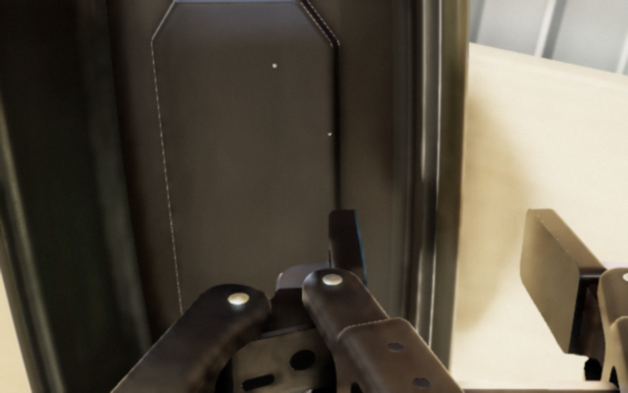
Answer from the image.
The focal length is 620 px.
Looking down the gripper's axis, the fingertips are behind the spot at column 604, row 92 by two centimetres.
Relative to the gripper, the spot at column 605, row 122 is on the right.
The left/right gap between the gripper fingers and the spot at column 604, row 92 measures five centimetres to the right.
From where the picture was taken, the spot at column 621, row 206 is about eighteen centimetres away.
